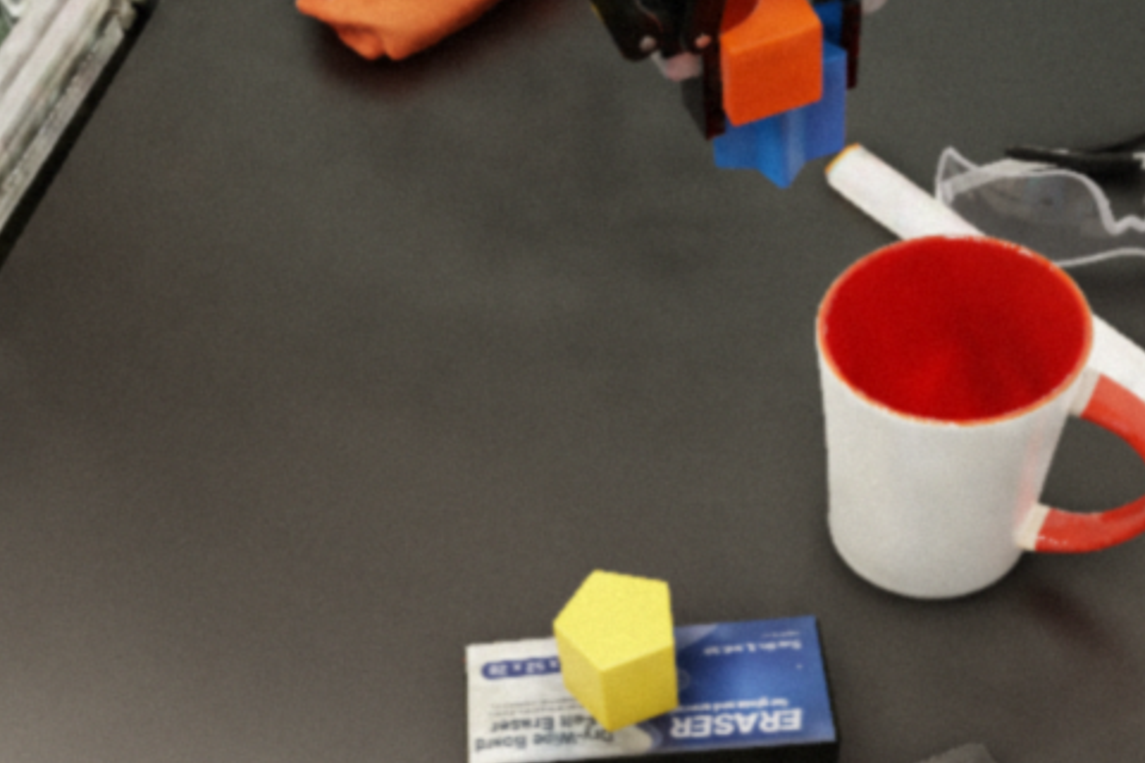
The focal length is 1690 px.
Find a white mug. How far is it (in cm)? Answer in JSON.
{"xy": [929, 358], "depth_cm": 63.4}
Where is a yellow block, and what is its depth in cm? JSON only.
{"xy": [607, 647], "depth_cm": 55.7}
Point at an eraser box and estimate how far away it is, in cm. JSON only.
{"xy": [723, 697], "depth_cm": 58.5}
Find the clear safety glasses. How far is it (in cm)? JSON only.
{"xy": [1069, 227], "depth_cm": 70.6}
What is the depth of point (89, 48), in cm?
96.6
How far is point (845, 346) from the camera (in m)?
0.61
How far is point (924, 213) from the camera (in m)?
0.74
